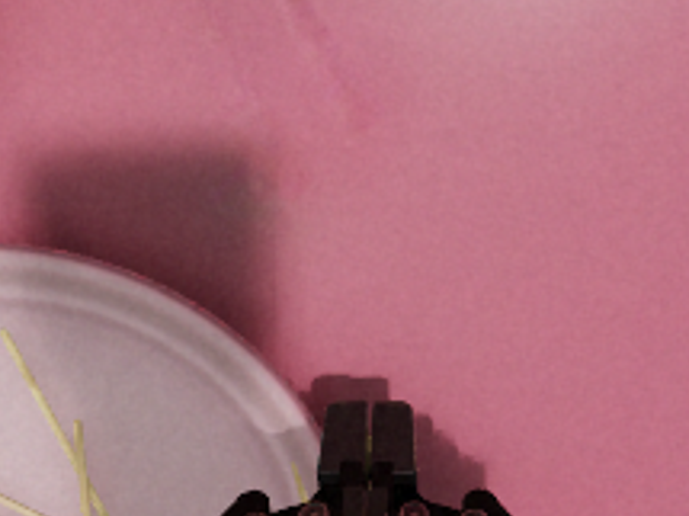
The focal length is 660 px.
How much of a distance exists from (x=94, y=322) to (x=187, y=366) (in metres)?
0.023

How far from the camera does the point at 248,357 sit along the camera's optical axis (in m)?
0.151

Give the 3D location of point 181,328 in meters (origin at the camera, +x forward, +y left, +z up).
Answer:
(0.150, 0.036, -0.015)

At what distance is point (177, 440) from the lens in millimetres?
167

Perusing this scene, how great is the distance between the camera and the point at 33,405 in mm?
167

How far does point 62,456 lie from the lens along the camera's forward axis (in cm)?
17.1

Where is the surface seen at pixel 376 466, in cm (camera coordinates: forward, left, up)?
(12.2, -0.6, -3.7)

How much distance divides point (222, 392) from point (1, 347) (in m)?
0.053

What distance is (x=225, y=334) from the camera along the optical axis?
0.489 ft

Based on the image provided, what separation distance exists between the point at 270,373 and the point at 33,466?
0.068 m

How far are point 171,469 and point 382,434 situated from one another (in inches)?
2.65

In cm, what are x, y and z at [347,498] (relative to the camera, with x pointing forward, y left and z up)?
(11.6, -0.1, -4.0)

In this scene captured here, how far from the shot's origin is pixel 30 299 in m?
0.153

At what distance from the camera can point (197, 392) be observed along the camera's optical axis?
16.2 cm

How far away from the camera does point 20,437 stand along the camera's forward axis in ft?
0.557

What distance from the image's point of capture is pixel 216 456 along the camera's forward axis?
6.62 inches
